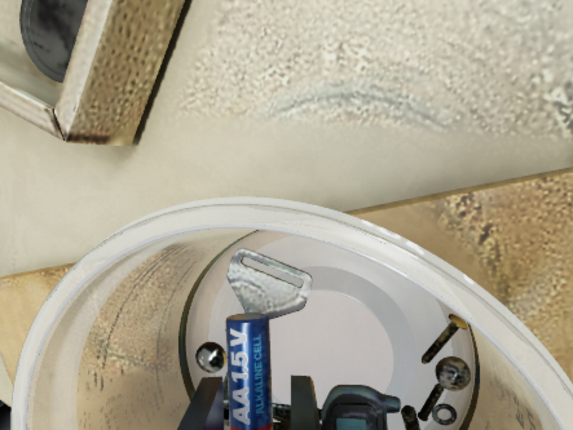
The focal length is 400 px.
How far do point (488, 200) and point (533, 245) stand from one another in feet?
0.061

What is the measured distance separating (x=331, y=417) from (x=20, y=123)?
175 mm

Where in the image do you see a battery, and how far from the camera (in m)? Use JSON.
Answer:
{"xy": [248, 342], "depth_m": 0.121}

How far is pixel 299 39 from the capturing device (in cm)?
14.7

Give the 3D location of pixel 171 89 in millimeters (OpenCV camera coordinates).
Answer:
(-44, -48, 162)

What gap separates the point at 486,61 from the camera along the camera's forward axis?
133 millimetres

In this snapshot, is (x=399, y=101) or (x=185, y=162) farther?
(x=185, y=162)

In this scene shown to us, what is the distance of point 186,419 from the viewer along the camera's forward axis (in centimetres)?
9.1

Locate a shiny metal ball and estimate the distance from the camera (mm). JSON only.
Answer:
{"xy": [206, 353], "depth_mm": 140}

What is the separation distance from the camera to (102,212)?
176 millimetres

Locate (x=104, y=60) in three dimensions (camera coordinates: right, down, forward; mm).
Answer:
(-55, -46, 128)

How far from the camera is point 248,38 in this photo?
15.2 cm

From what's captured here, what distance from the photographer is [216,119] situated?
158 millimetres

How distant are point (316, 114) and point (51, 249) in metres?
0.134

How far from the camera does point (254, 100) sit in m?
0.154

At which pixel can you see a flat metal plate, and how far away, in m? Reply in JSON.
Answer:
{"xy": [245, 280], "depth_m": 0.135}

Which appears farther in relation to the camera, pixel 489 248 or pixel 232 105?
pixel 232 105

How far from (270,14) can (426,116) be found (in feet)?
0.213

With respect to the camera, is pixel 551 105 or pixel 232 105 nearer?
pixel 551 105

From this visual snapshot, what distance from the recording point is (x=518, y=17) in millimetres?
130
